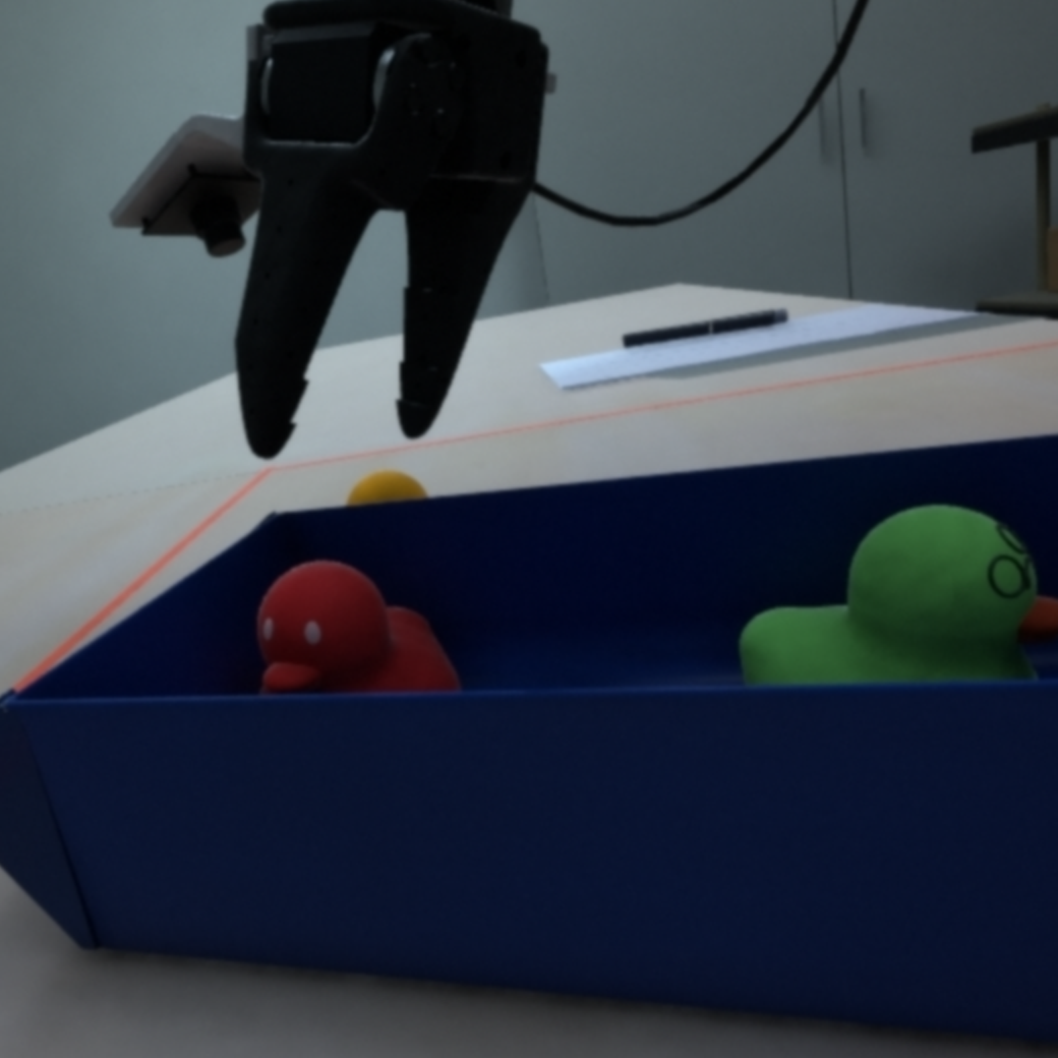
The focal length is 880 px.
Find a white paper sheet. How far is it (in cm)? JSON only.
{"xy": [840, 325], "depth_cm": 69.1}
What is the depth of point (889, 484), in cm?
17.7
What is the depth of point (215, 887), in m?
0.133
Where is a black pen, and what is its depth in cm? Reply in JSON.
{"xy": [732, 325], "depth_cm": 76.2}
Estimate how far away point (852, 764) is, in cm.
9.7
